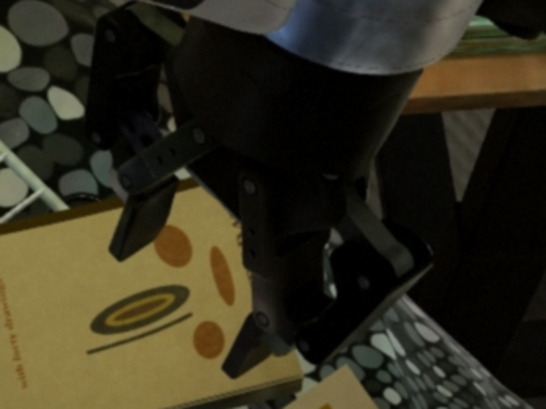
Q1. Work out how far the point at (498, 120) is from the point at (16, 304). I need it in centimeters. Round it.
A1. 75 centimetres

Q2. Where along the depth axis is the point at (7, 217), counting from the camera, in centimeters? Round it.
A2. 89 centimetres

Q3. how far between the point at (298, 272) and the point at (189, 406)
I need it in centimeters. Round it.
A3. 18 centimetres

Q4. Measure the point at (403, 298) to the point at (7, 217), straight line. I need it in centimeters. Round it.
A4. 60 centimetres

Q5. Tell me whether the point at (298, 272) is closer to the camera than the point at (16, 304).
A5. Yes

Q6. what depth is the point at (498, 120) at
I need it in centimeters. Round it.
A6. 153 centimetres

Q7. distance camera the point at (403, 298)
I need it in centimeters. Round it.
A7. 145 centimetres

Q8. What's the camera depth reading for the point at (189, 406), in centimeters? Round it.
A8. 83 centimetres

